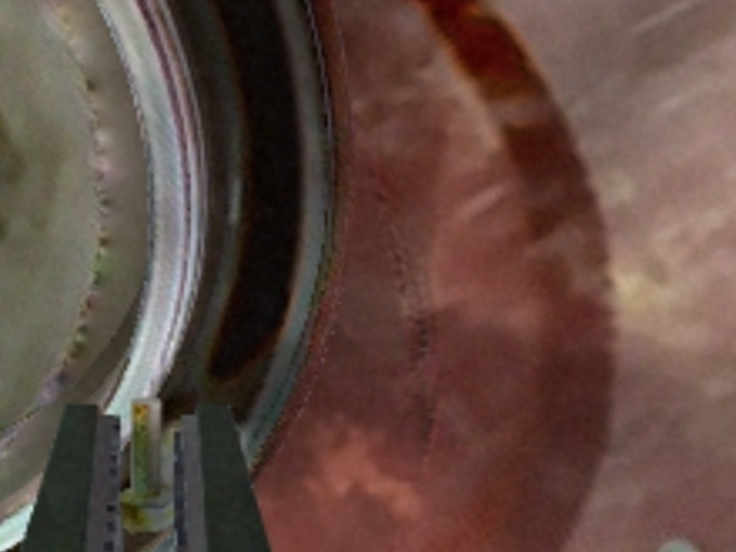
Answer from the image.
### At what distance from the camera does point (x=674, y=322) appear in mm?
Somewhere near 231 millimetres.

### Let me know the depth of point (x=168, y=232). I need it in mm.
Close to 182 millimetres.

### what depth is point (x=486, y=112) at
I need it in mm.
Point (x=486, y=112) sits about 219 millimetres away.

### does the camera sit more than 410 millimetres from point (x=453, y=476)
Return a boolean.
False

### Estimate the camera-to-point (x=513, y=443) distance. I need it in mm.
The depth is 239 millimetres.

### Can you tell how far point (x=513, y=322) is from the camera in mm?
Somewhere near 232 millimetres.

